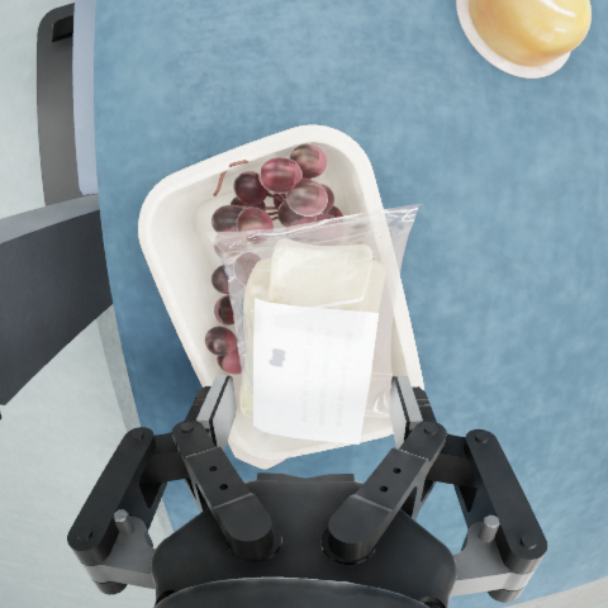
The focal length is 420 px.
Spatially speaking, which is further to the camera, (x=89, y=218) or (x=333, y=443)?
(x=89, y=218)

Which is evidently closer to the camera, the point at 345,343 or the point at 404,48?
the point at 345,343

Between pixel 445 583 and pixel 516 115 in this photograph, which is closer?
pixel 445 583

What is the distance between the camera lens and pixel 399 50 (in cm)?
22.4

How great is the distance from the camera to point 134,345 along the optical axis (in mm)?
288

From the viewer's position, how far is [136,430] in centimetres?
14.2

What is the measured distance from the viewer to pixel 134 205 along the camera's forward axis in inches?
10.06

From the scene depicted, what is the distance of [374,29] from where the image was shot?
0.721ft

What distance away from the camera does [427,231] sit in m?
0.263

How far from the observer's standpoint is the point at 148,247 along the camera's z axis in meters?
0.207

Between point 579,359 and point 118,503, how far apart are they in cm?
34.5

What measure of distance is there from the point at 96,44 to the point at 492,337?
34.8 centimetres

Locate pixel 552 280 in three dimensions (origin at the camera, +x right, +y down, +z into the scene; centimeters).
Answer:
(18.5, -2.0, 27.4)

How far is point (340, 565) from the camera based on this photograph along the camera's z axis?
3.58 inches

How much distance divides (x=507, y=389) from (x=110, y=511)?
29.8cm

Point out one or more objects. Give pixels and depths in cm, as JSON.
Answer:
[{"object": "jelly cup", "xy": [542, 19], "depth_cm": 17.0}, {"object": "dark red grapes", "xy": [285, 174], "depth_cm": 17.8}, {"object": "packaged food", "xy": [300, 279], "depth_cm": 17.8}]

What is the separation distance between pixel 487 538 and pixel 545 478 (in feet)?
1.060

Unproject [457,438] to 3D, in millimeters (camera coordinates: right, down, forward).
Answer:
(57, 50, 142)
